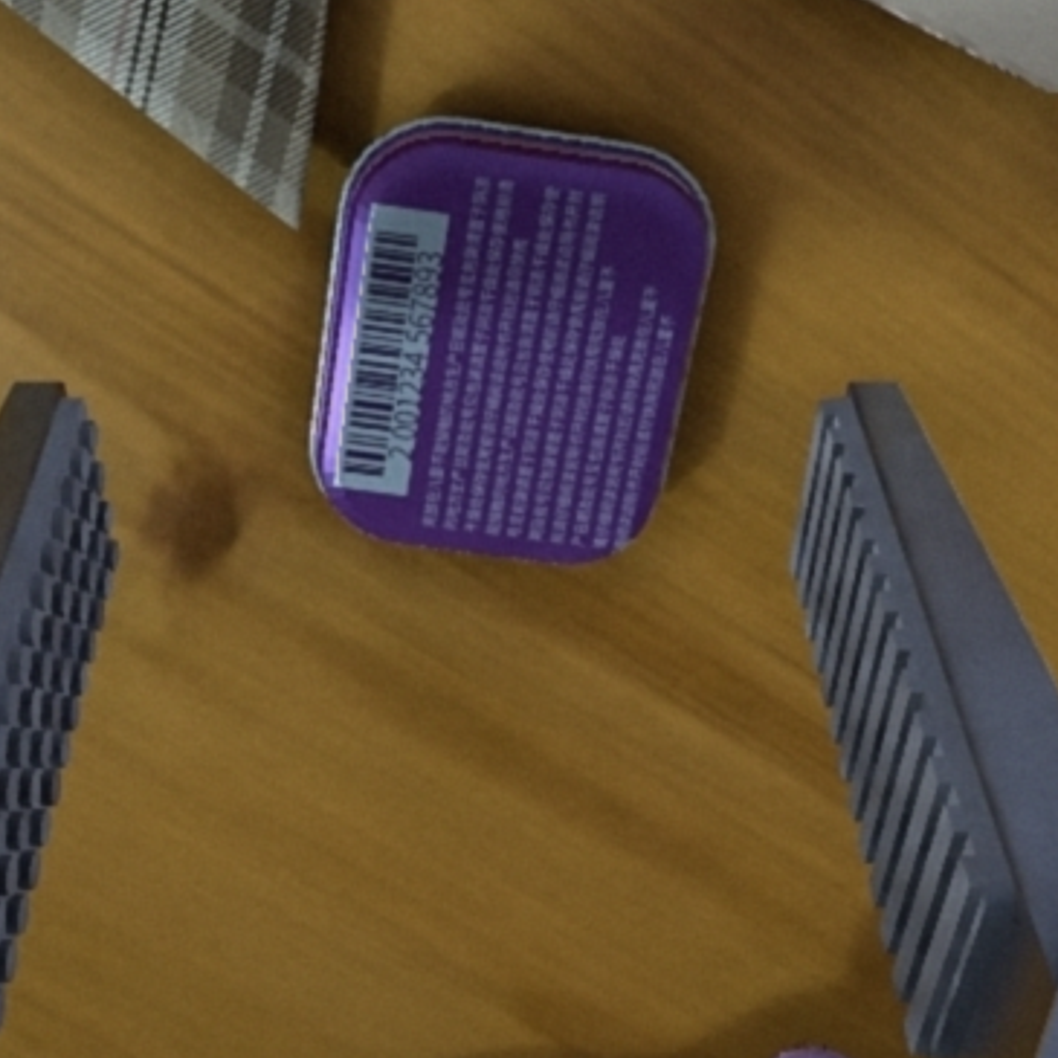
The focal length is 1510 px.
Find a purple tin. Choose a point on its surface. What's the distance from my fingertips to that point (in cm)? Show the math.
Where the fingertips would meet: at (456, 438), depth ~ 15.5 cm
Purple tin: at (485, 247), depth ~ 18.4 cm
Forward = object depth - fingertip depth = 18.4 - 15.5 = 2.9 cm
Right of the fingertips ~ 0.4 cm
Down from the fingertips ~ -2.1 cm
Distance = sqrt(forward**2 + right**2 + down**2) = sqrt(2.9**2 + 0.4**2 + (-2.1)**2) = 3.6 cm
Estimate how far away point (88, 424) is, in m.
0.142
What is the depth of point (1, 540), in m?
0.126
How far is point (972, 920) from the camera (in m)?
0.103
